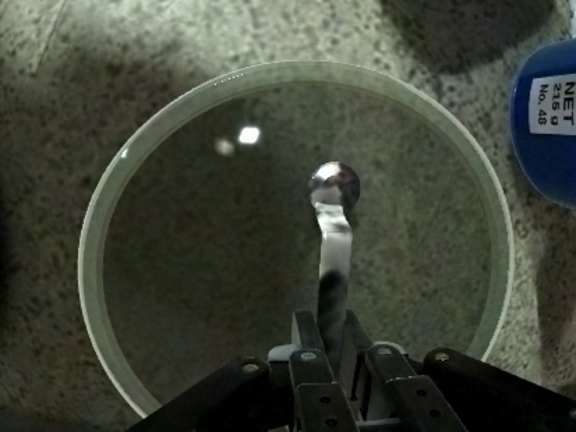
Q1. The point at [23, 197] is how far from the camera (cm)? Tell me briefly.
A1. Roughly 17.8cm.

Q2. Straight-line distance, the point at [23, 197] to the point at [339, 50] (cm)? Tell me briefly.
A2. It's about 17.0cm.

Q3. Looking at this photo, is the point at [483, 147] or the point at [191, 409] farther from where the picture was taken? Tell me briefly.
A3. The point at [483, 147], I'd say.

